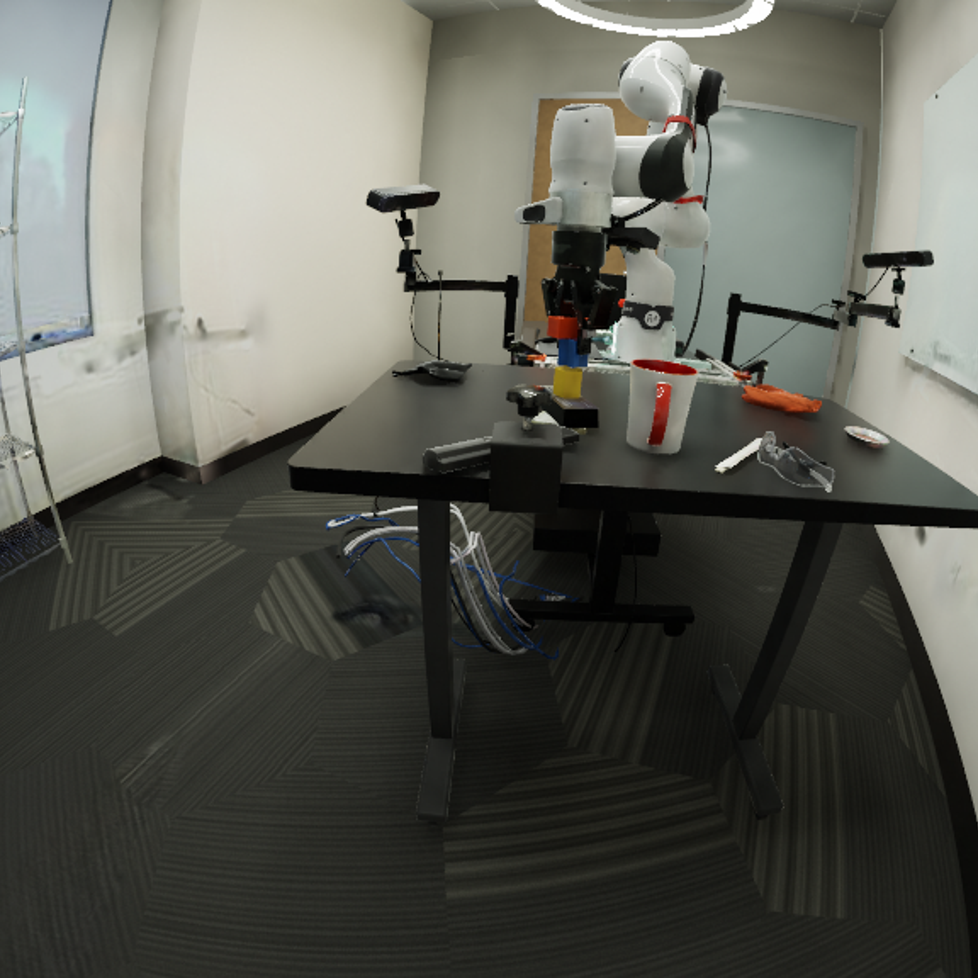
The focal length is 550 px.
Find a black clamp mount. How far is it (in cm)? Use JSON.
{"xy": [528, 445], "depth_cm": 56.7}
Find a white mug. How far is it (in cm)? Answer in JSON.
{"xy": [673, 389], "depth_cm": 65.4}
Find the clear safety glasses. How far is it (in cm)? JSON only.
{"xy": [800, 462], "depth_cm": 63.8}
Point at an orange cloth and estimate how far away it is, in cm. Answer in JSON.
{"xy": [780, 403], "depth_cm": 97.0}
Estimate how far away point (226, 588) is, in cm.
167.8
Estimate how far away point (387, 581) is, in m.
1.837
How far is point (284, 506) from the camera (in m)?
2.279
